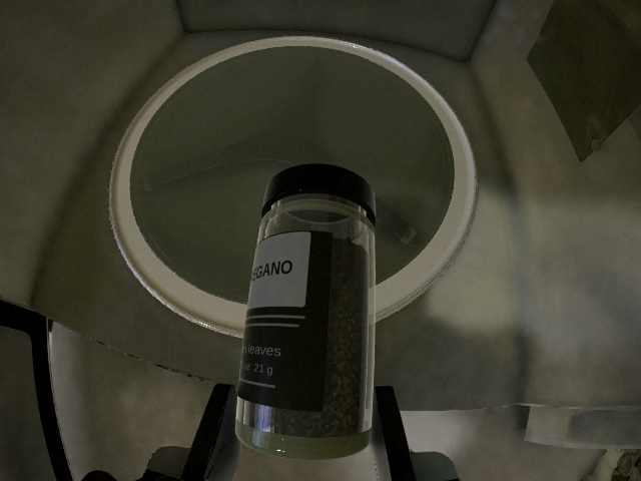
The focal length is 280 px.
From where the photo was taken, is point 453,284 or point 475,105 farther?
point 475,105

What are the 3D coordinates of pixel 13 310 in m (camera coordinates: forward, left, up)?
(0.119, 0.232, -0.053)

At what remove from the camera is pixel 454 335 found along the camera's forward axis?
0.144m

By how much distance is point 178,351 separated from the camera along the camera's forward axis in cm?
13.5

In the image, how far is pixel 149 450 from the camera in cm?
14.7

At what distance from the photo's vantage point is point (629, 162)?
73 millimetres

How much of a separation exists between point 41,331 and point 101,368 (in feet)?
0.209

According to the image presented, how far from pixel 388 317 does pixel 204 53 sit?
30.5 cm

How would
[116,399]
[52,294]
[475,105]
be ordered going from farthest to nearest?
[475,105] > [116,399] > [52,294]

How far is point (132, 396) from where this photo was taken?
0.163 m

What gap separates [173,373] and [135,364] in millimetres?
35

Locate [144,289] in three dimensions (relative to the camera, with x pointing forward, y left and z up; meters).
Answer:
(0.151, 0.109, -0.030)

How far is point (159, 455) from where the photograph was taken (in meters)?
0.054

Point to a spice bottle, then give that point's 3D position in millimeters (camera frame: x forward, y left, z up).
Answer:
(304, 359), at (69, 4, -30)

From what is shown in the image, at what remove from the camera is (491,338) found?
0.144 metres

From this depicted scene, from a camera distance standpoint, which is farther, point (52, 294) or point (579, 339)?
point (52, 294)

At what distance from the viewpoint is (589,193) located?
0.339 feet

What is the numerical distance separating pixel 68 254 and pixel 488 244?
298mm
